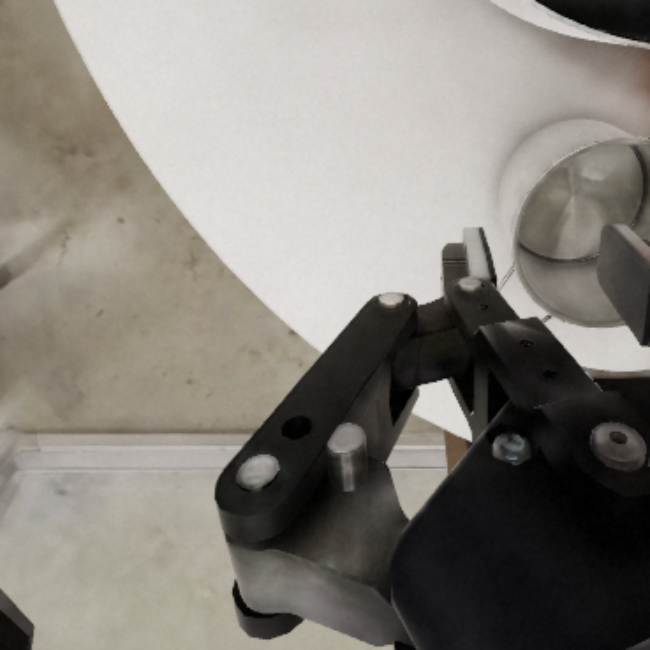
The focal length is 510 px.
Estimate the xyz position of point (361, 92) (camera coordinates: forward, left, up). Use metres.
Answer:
(0.256, -0.020, 0.124)

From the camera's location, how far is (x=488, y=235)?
288 millimetres

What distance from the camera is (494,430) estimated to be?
0.276ft

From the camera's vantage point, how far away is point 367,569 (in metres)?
0.08

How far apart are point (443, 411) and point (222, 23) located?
0.27 m

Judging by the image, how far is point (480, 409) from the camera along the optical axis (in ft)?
0.34

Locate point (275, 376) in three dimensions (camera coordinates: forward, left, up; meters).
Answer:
(1.350, 0.090, -0.097)

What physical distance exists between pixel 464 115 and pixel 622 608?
0.802 feet

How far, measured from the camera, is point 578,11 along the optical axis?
0.663ft

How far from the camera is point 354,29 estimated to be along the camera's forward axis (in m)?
0.24

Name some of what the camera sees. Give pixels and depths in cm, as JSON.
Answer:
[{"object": "small metal pot", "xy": [592, 192], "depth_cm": 26.1}]

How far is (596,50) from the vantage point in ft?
0.72

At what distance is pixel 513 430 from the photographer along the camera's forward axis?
83 millimetres
